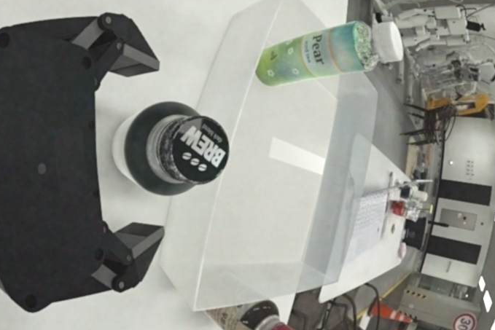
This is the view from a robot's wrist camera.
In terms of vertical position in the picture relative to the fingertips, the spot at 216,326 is further down.
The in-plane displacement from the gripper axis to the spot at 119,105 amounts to 7 cm to the left and 4 cm up.
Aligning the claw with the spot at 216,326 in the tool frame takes 1 cm to the left and 26 cm down.
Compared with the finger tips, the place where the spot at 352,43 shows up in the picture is higher.
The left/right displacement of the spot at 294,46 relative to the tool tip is 10 cm to the right.
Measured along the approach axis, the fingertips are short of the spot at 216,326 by 10 cm.
